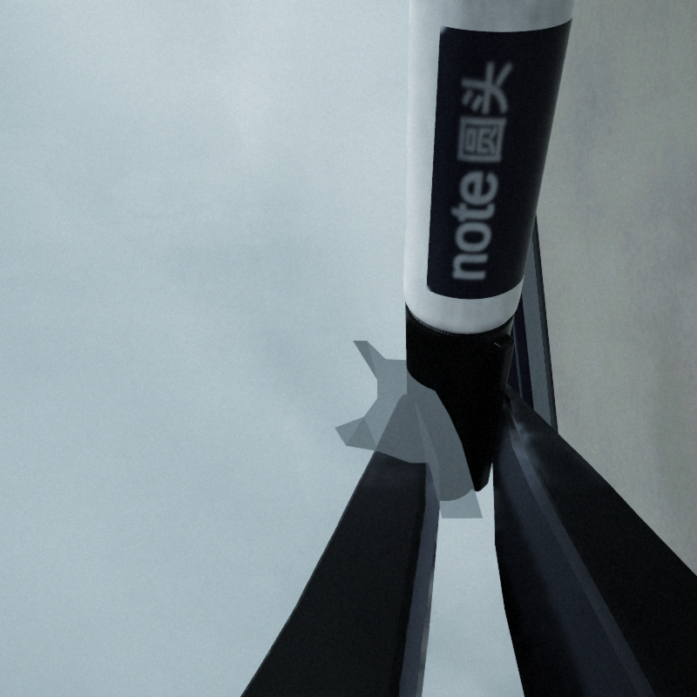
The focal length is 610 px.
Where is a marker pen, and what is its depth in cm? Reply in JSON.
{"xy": [520, 49], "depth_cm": 5.3}
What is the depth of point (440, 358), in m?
0.078
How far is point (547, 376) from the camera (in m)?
0.239
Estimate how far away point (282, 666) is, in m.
0.047
